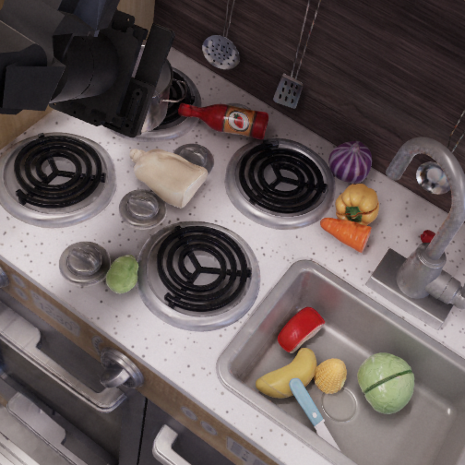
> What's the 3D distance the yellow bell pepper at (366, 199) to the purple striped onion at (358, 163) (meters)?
0.060 meters
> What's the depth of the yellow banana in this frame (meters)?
0.804 meters
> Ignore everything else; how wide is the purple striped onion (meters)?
0.052 meters
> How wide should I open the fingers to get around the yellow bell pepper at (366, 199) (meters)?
0.049 meters
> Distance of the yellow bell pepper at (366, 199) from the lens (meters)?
0.853 meters
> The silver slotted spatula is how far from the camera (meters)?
0.915 meters
